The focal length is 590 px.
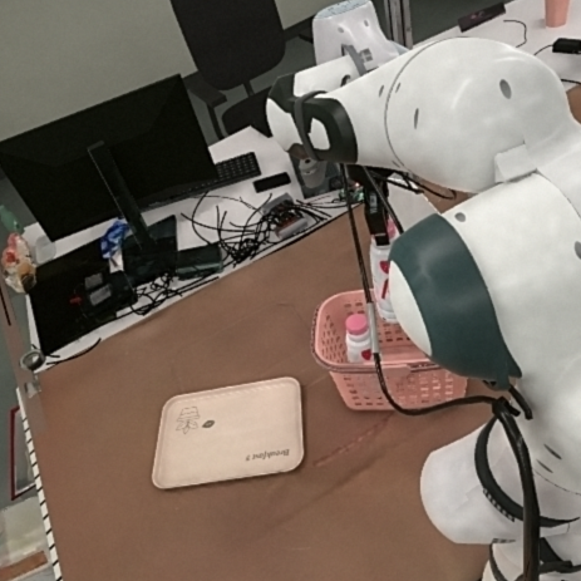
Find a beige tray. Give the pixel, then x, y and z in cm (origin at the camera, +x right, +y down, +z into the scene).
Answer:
[208,429], at (-16.9, 28.8, 120.8)

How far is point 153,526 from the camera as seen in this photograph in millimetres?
1083

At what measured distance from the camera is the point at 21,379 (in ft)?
4.758

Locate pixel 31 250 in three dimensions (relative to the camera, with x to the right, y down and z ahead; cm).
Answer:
(-84.0, -13.0, 189.4)

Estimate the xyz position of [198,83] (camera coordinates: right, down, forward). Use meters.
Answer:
(-0.405, -0.913, 2.601)

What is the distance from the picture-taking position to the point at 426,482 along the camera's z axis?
61.3 cm

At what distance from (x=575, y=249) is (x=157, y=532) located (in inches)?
37.91

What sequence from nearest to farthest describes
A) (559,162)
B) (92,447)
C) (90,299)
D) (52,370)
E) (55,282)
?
1. (559,162)
2. (92,447)
3. (52,370)
4. (90,299)
5. (55,282)

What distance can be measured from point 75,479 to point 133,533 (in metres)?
0.202

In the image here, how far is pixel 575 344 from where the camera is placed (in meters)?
0.363

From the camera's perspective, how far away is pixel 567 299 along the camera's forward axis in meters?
0.342

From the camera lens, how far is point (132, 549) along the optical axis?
1.060 metres

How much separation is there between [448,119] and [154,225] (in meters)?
1.506

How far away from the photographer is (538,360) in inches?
14.41

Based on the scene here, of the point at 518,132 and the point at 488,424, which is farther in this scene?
the point at 488,424

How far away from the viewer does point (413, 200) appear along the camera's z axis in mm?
1314

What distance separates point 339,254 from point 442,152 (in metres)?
1.117

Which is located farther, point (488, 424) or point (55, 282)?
point (55, 282)
